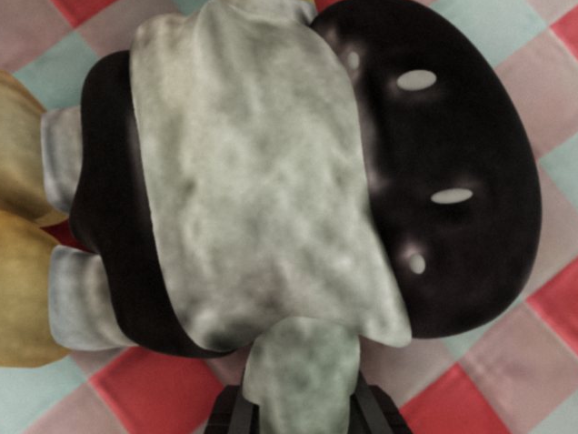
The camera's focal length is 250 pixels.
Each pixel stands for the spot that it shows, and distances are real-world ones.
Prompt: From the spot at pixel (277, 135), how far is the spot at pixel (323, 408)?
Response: Looks like 7.1cm.

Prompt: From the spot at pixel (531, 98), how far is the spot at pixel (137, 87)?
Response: Looks like 15.1cm.

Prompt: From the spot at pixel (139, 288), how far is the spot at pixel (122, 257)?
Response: Looks like 1.0cm.

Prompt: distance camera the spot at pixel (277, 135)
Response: Roughly 5.9cm from the viewpoint.

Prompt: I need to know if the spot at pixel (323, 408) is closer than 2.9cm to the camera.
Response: no

